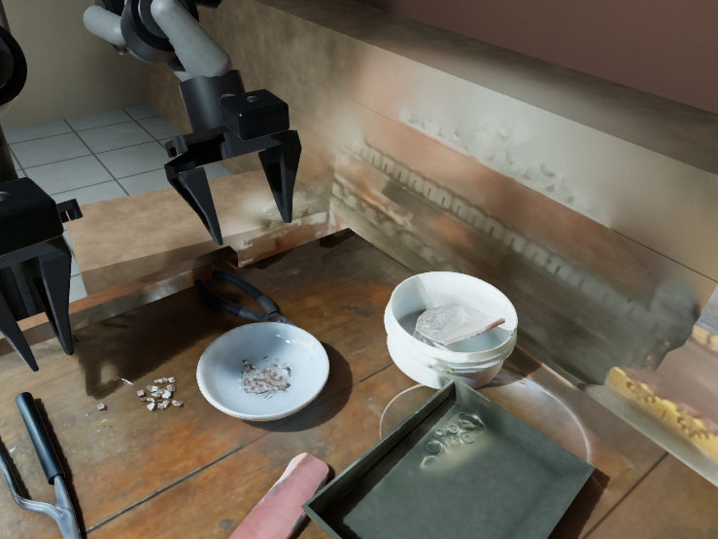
Prompt: Distance of the white bowl at [301, 355] from the lens in millimeters? Leave out the unit.
Response: 453

Prompt: Please compute the straight-line distance between the long nose pliers at [71, 537] and the metal tray at [444, 477]. [millimeters] Leave out the unit.
Response: 240

Prompt: Please report the distance between the lens and the metal tray at [444, 477]. [millimeters] Leave out the unit.
Response: 386

Prompt: Would you say the point at [404, 333] or the point at [168, 518] is farther from the camera?
Response: point at [404, 333]

Prompt: Quick one: depth of the long nose pliers at [71, 537] in millimeters? Leave out the unit.
Response: 330

